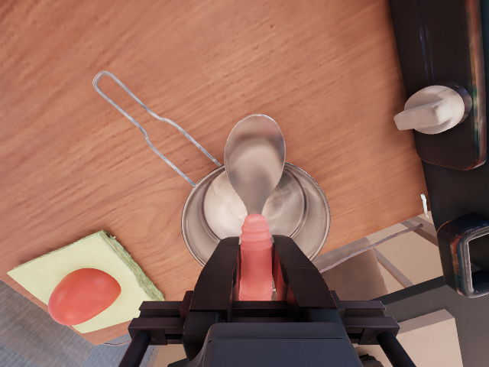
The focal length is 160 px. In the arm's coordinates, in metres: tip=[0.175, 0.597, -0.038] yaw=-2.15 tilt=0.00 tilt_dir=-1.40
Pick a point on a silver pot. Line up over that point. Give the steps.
Silver pot: pixel (225, 212)
Going straight down, the gripper lands at: (252, 217)
Offset right in the picture ≈ -0.024 m
Offset up in the picture ≈ 0.004 m
Picture right, in the arm's axes = (cos(yaw), sin(yaw)) = (cos(-2.15), sin(-2.15)) = (-0.547, -0.837)
Picture up, in the arm's axes = (-sin(yaw), cos(yaw)) = (0.837, -0.547)
Move = offset right × picture right + offset up × picture up = -0.024 × (-0.547, -0.837) + 0.004 × (0.837, -0.547) = (0.016, 0.018) m
New position = tip + move = (0.175, 0.597) + (0.016, 0.018) = (0.191, 0.615) m
Distance to move = √(0.016² + 0.018²) = 0.024 m
Lined up already (within 0.02 m)? 0.024 ≥ 0.02, so no
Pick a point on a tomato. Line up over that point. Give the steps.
Tomato: pixel (74, 307)
Going straight down, the gripper lands at: (252, 217)
Offset right in the picture ≈ -0.148 m
Offset up in the picture ≈ -0.067 m
Picture right, in the arm's axes = (cos(yaw), sin(yaw)) = (cos(-2.15), sin(-2.15)) = (-0.547, -0.837)
Picture up, in the arm's axes = (-sin(yaw), cos(yaw)) = (0.837, -0.547)
Move = offset right × picture right + offset up × picture up = -0.148 × (-0.547, -0.837) + (-0.067) × (0.837, -0.547) = (0.025, 0.161) m
New position = tip + move = (0.175, 0.597) + (0.025, 0.161) = (0.200, 0.758) m
Distance to move = √(0.025² + 0.161²) = 0.163 m
Lined up already (within 0.02 m)? 0.163 ≥ 0.02, so no
